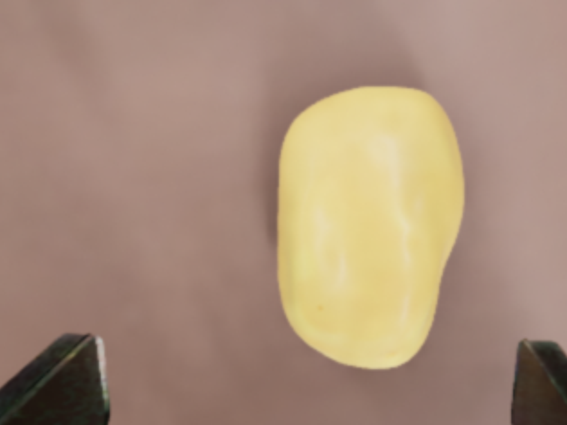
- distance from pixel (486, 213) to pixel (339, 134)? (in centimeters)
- About 7.7cm
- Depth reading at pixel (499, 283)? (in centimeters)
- About 19.7cm
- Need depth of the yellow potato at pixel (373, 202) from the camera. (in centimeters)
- About 14.5cm
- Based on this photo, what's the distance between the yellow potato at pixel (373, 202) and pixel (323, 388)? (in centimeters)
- About 10.7cm
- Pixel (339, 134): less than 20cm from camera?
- Yes
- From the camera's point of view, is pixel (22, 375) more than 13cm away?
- No
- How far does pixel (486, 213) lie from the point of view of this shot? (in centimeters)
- About 19.1cm
